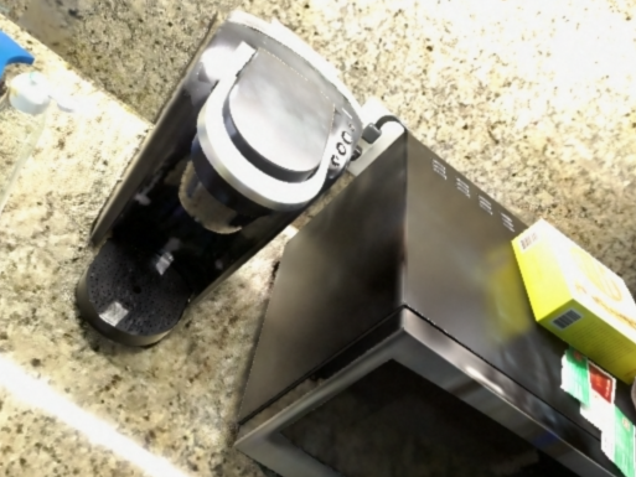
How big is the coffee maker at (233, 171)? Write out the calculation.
True size ≈ 30.0 cm
Endpoints: (174, 266), (304, 60)
Apparent size = √((304 - 174)² + (266 - 60)²) = 244 px
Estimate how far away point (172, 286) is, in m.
0.700
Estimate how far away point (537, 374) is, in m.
0.562
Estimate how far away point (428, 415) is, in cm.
53.2
